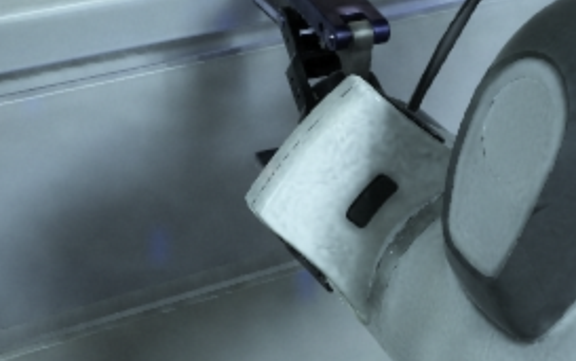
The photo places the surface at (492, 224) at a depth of 40 cm.
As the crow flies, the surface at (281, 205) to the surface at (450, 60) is 33 cm.
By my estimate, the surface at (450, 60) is 77 cm from the camera.
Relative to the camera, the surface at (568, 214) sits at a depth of 37 cm.
